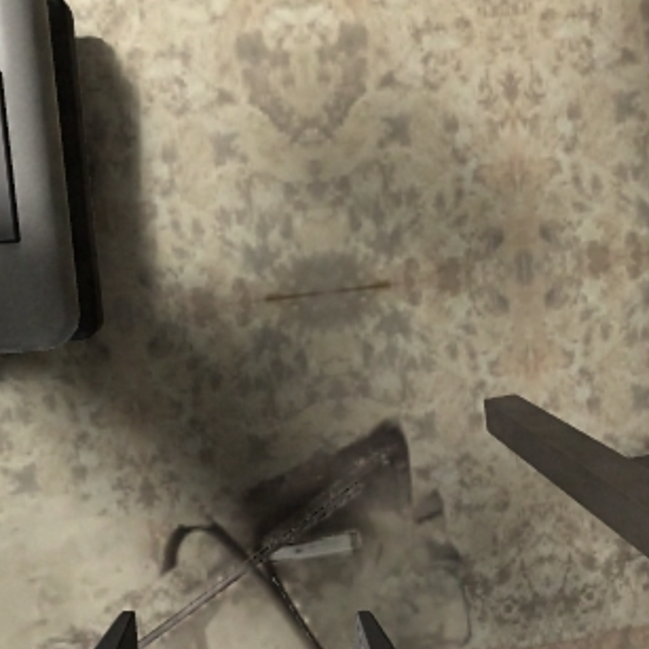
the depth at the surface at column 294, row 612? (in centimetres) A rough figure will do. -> 85
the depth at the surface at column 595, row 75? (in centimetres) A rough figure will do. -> 76
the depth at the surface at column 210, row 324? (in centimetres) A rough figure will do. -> 71
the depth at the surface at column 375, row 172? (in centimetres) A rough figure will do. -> 72
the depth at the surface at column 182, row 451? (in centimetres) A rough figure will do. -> 75
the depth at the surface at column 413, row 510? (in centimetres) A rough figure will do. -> 86
